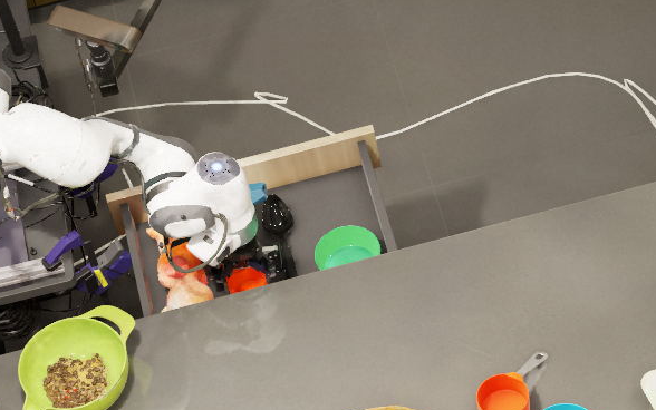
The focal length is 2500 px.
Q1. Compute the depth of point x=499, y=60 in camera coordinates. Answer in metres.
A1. 5.79

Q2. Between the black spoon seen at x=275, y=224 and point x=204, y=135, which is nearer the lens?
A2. black spoon seen at x=275, y=224

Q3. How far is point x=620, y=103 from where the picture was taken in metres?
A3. 5.67

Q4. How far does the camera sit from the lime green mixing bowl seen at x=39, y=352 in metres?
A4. 4.29

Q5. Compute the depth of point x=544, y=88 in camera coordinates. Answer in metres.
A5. 5.73

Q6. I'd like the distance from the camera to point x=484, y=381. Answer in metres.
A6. 4.13

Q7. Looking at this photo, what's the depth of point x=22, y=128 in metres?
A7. 4.02

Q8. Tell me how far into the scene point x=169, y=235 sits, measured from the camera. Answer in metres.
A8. 4.25

